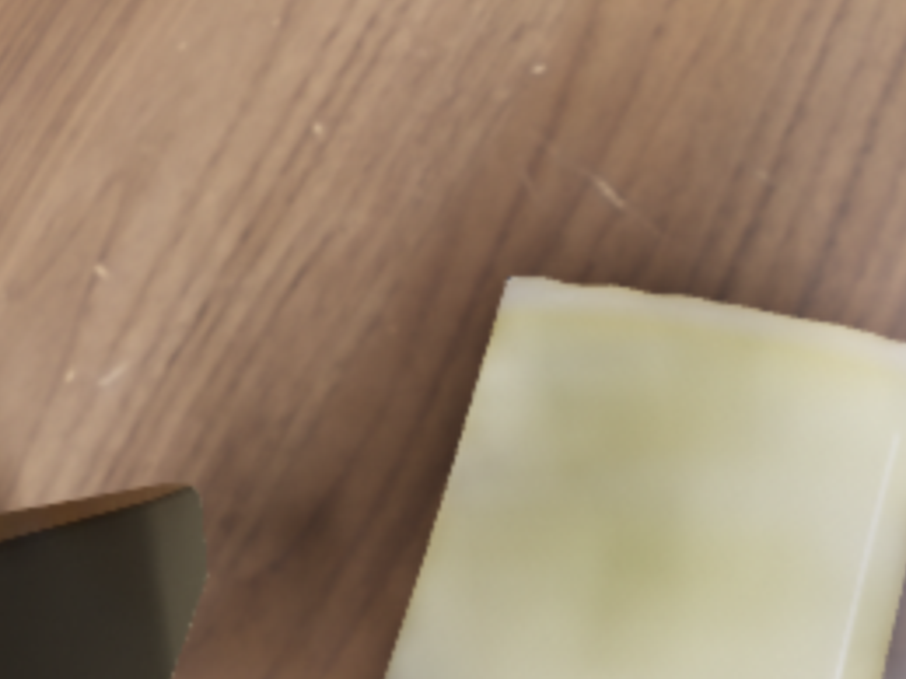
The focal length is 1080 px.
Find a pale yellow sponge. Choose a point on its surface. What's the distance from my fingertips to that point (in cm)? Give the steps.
Where the fingertips would meet: pixel (615, 545), depth ≈ 10.9 cm
Pale yellow sponge: pixel (697, 453), depth ≈ 15.8 cm
Ahead = object depth - fingertip depth = 15.8 - 10.9 = 4.9 cm
Right of the fingertips ≈ 1.5 cm
Down from the fingertips ≈ -0.5 cm
Total distance = √(ahead² + right² + down²) = √(4.9² + 1.5² + (-0.5)²) = 5.1 cm
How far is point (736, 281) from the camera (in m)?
0.185
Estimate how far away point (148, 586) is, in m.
0.092
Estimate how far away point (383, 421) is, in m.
0.187
